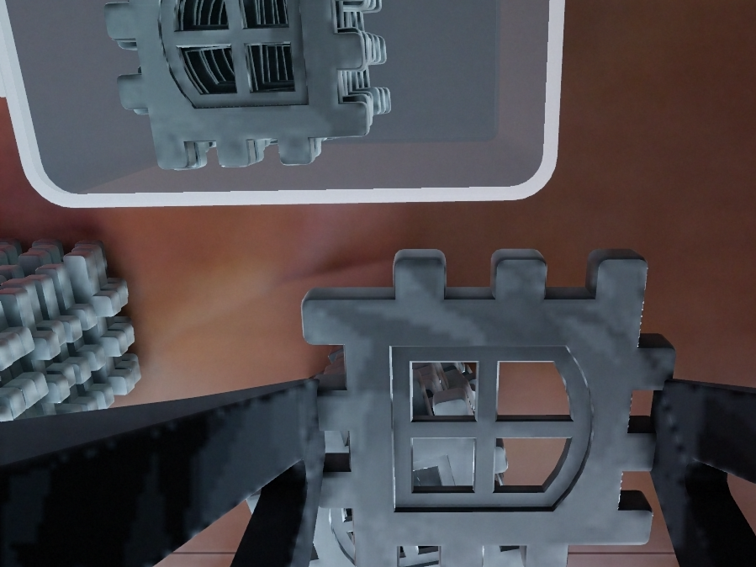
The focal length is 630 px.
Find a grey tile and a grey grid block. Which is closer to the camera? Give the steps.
Grey tile: at (60, 288), depth: about 19.4 cm
Grey grid block: at (557, 322), depth: about 8.9 cm
Compare the depths: 8.9 < 19.4
Closer: grey grid block
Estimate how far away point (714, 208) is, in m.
0.206
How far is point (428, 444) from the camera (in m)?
0.138
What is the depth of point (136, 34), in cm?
13.4
